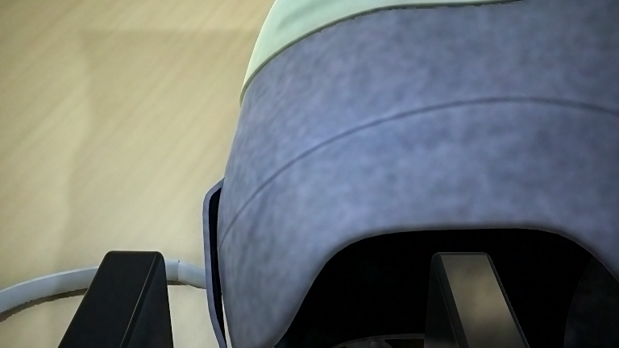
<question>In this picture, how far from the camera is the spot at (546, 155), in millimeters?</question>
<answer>approximately 86 mm</answer>
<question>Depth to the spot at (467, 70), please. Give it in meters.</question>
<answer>approximately 0.09 m</answer>
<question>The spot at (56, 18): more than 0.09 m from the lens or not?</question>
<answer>yes</answer>
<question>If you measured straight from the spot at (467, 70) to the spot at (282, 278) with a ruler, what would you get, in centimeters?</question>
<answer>approximately 4 cm</answer>
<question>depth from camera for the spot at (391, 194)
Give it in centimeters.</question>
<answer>approximately 9 cm</answer>
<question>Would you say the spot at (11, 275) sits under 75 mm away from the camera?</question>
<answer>no</answer>
